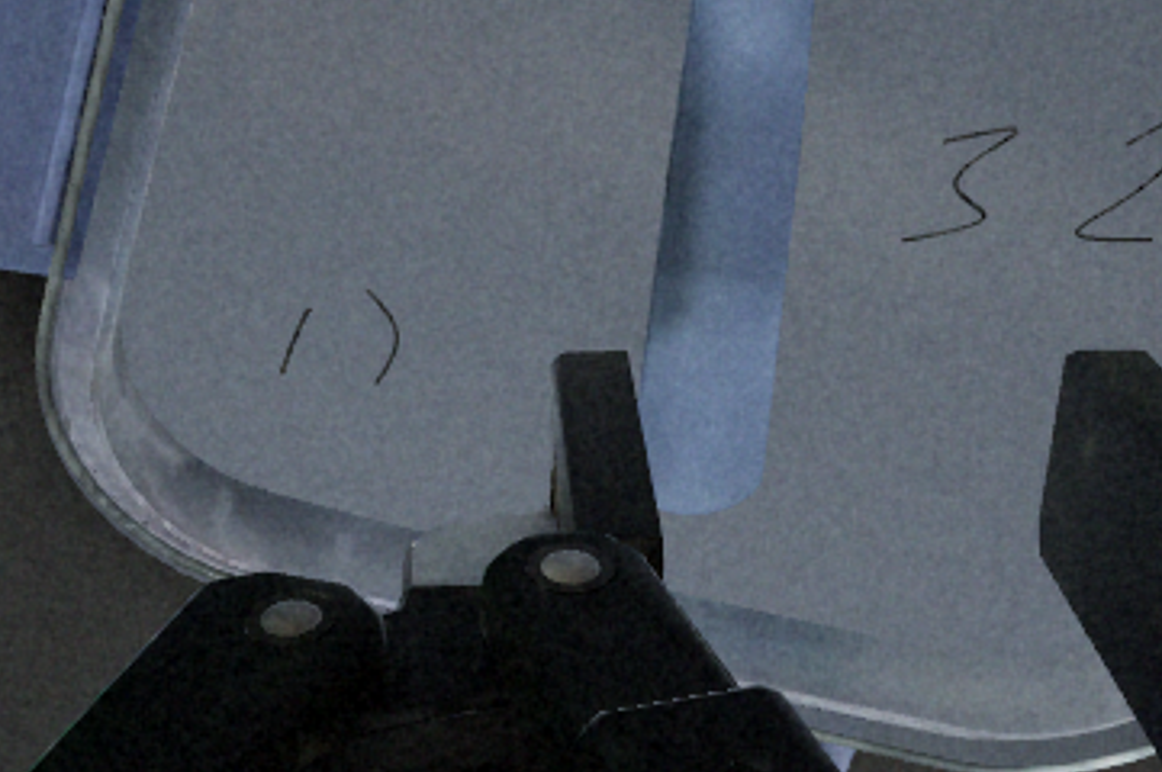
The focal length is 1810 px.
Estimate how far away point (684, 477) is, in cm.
23.6
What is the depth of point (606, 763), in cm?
9.6
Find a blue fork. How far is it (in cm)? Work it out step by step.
Position in the image: (719, 104)
Endpoints: (666, 167), (798, 182)
Span in the image = √((798 - 666)² + (182 - 167)²) = 133 px
True span ≈ 1.5 cm
Depth = focal length × true span / span in the image = 1810 × 1.5 / 133 = 20.4 cm
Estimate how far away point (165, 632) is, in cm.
11.4
